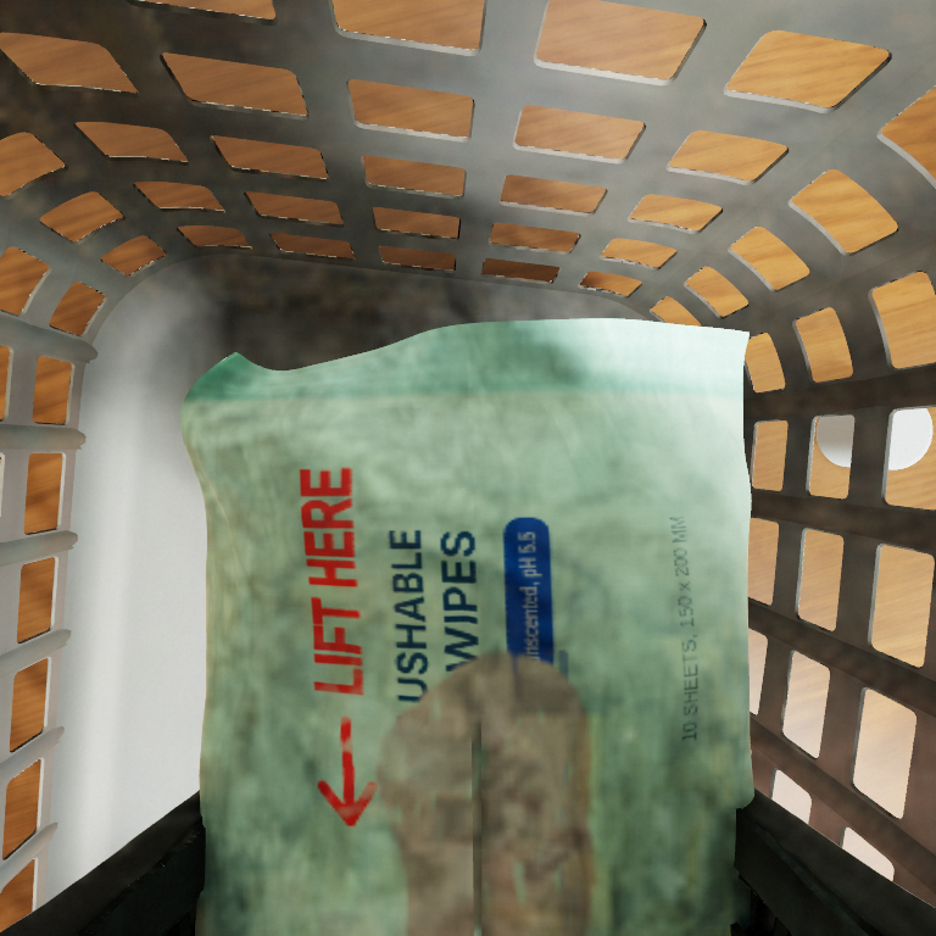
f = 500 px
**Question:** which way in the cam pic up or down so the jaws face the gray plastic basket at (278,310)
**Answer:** Up.

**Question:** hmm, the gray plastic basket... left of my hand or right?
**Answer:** Left.

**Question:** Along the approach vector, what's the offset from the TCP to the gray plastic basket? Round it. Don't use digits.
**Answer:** Fourteen centimetres.

